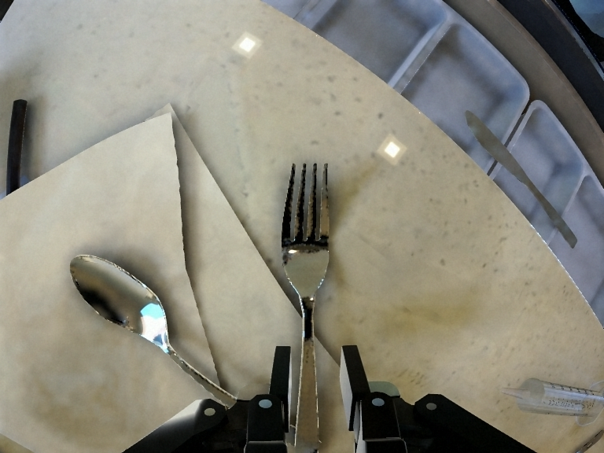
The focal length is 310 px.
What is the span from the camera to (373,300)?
174 mm

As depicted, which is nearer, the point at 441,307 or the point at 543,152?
the point at 441,307

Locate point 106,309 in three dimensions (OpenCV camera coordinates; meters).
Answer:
(-0.118, 0.050, 0.159)

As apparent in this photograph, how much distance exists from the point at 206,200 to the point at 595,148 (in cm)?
41.5

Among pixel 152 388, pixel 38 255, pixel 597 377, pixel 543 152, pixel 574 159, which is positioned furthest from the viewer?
pixel 543 152

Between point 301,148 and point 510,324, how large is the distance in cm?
18.7

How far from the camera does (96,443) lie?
16.6 cm

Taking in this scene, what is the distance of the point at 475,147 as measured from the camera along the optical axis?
1.010 feet

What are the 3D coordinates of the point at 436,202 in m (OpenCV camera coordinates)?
(0.076, -0.014, 0.165)

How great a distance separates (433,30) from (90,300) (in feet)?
1.243

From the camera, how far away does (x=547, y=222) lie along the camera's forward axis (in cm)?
29.8

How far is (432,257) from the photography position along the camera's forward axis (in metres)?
0.170

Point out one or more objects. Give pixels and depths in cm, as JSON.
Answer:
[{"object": "dark strip", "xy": [14, 175], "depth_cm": 14.4}, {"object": "silver cutlery", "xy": [118, 292], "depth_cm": 16.1}, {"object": "table knife", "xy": [487, 137], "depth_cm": 26.8}, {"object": "silver fork", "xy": [305, 267], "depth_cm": 16.4}, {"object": "clear graduated cylinder", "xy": [576, 399], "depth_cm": 16.8}]

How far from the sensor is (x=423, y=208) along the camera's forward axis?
0.166m

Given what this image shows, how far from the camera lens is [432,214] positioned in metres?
0.166

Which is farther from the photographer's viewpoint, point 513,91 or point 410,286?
point 513,91

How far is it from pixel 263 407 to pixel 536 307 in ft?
0.673

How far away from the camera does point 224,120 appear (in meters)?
0.156
